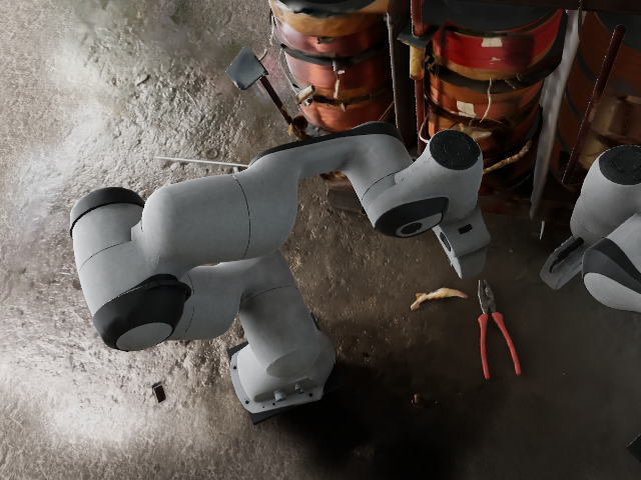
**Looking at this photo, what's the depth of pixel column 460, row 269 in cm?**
105.3 centimeters

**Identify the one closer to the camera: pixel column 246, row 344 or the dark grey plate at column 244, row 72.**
The dark grey plate at column 244, row 72

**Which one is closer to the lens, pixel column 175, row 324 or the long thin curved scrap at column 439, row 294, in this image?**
Pixel column 175, row 324

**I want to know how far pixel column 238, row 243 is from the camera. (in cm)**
80.4 centimeters

